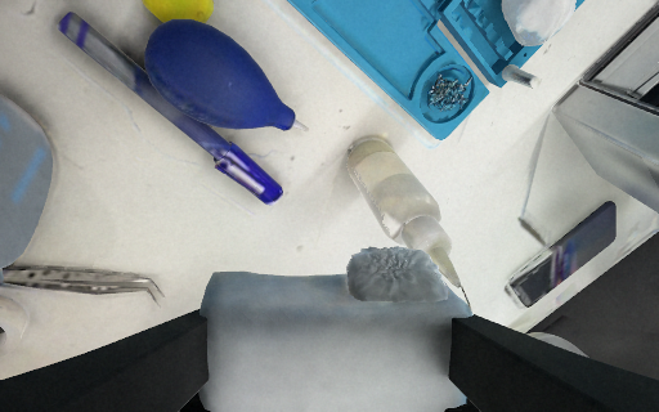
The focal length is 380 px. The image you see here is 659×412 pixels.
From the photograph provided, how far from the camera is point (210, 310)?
2.22 inches

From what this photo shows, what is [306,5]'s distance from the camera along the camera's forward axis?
0.188m

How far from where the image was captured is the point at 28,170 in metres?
0.188

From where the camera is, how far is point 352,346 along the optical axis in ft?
0.184

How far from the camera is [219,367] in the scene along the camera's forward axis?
5.6 centimetres

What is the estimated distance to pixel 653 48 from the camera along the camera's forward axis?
0.790ft

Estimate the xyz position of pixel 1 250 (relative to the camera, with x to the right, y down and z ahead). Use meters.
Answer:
(-0.180, 0.024, 0.208)

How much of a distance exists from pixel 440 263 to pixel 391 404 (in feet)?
0.420

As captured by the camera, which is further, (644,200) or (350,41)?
(644,200)

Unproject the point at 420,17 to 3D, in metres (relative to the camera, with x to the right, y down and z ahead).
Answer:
(0.051, -0.105, 0.211)

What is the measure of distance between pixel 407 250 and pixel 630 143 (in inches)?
9.42

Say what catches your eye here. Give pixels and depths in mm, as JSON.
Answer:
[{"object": "silver tool organiser", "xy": [606, 124], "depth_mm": 244}, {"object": "organiser drawer", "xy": [615, 79], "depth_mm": 250}, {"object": "blue air blower", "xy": [198, 83], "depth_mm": 160}, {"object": "blue pen", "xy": [76, 28], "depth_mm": 161}, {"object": "phone", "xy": [555, 264], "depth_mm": 393}, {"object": "needle tip flux bottle", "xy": [390, 178], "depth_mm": 213}]

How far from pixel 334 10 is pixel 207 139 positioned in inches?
3.72

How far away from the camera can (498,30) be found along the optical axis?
0.229 metres

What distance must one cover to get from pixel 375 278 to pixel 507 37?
232 mm

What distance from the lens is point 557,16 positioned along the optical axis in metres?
0.198

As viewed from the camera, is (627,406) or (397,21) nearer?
(627,406)

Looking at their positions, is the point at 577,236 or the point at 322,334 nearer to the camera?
the point at 322,334
